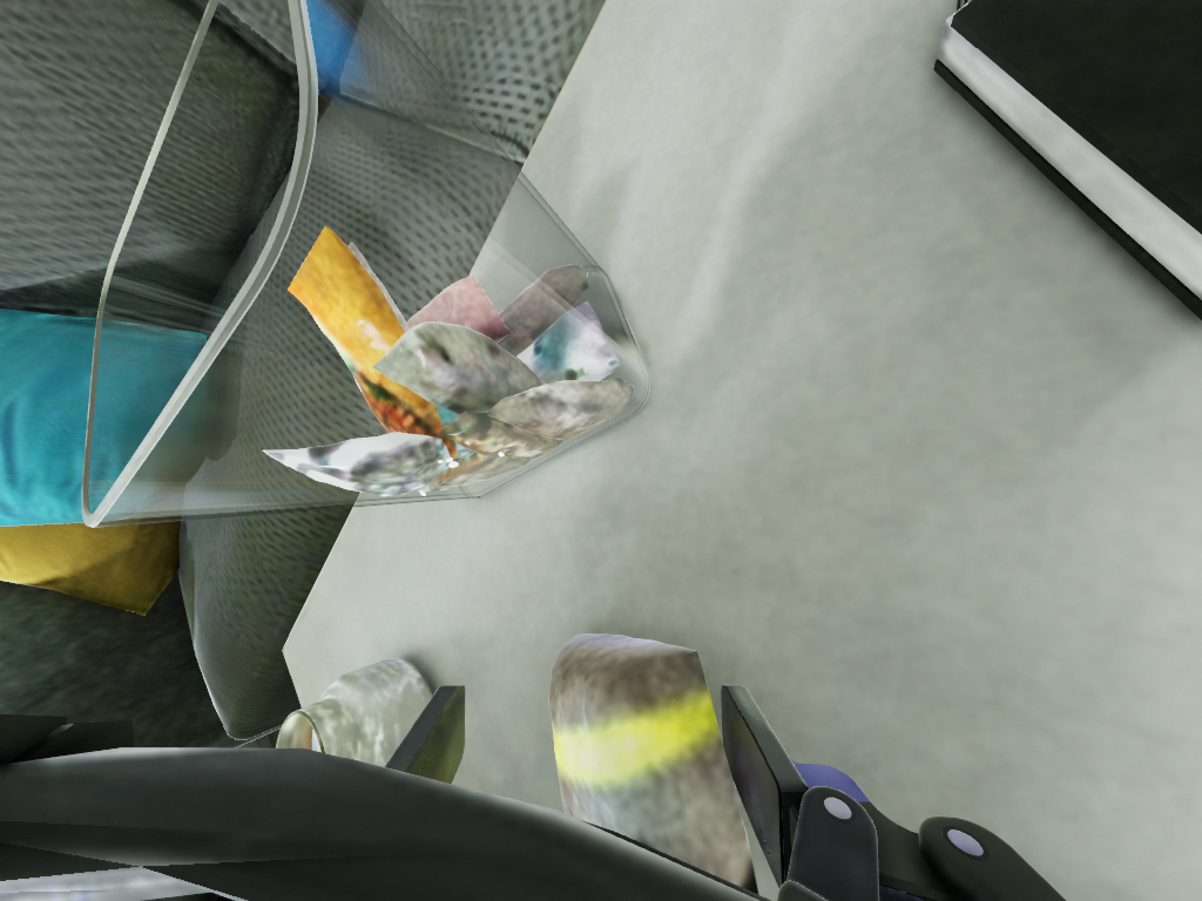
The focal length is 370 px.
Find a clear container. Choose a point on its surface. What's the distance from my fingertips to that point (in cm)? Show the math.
Where the fingertips would meet: at (594, 696), depth: about 12.4 cm
Clear container: at (288, 175), depth: about 13.1 cm
Ahead = object depth - fingertip depth = 13.1 - 12.4 = 0.7 cm
Right of the fingertips: about -10.7 cm
Down from the fingertips: about -17.8 cm
Total distance = sqrt(ahead^2 + right^2 + down^2) = sqrt(0.7^2 + (-10.7)^2 + (-17.8)^2) = 20.8 cm
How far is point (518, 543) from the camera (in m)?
0.22
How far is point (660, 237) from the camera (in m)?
0.19
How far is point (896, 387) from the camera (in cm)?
13.7
